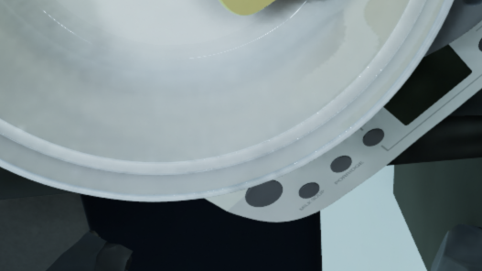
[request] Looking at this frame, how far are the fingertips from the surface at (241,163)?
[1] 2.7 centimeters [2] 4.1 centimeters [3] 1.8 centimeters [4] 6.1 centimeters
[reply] [2] 4.1 centimeters
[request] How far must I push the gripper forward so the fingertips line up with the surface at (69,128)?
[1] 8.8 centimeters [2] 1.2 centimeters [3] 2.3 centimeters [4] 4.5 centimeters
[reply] [4] 4.5 centimeters
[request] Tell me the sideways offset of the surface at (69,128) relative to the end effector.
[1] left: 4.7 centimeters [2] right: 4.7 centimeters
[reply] [1] left: 4.7 centimeters
